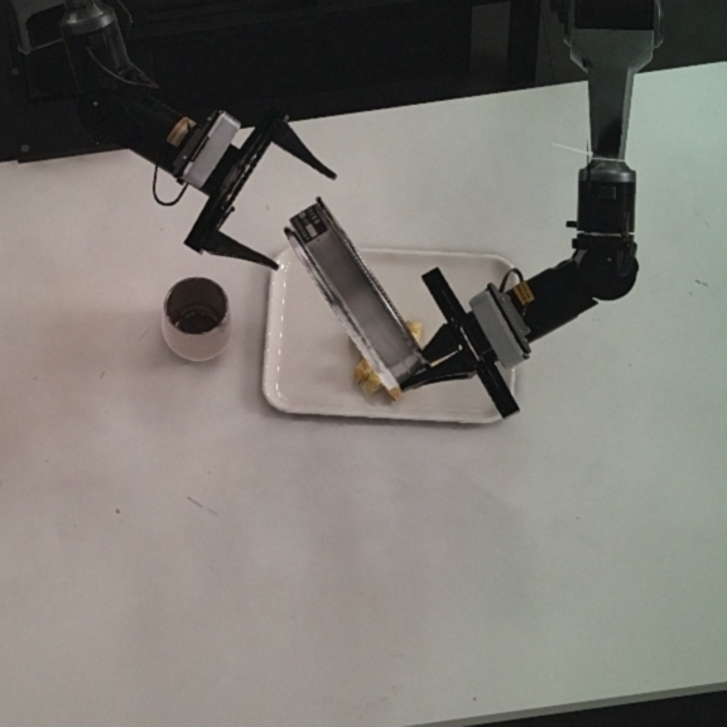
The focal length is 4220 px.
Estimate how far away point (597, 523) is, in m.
4.320
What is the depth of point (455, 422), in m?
4.376
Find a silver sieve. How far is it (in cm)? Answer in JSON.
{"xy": [384, 328], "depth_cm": 410.9}
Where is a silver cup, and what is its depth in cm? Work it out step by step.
Pixel: (184, 318)
Endpoints: (197, 276), (197, 360)
Span in pixels = 360 - 276 = 84 px
Real span ≈ 8.8 cm
Distance = focal length × real span / span in pixels = 4220 × 8.8 / 84 = 442.1 cm
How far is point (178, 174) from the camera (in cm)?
414.4
